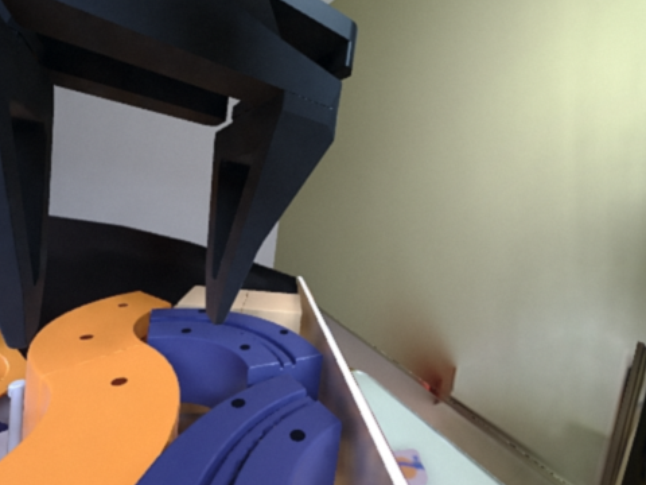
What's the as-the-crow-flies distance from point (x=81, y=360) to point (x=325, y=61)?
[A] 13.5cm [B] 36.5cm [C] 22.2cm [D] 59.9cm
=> A
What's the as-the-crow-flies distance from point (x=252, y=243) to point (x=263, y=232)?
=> 0.5cm
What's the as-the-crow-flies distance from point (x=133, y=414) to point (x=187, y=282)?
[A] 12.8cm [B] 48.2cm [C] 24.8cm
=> A
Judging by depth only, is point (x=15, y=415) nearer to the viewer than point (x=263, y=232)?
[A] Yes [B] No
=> B
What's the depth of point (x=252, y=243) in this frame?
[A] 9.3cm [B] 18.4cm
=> A
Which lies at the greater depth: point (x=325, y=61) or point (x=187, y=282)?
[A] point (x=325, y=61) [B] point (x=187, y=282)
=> B
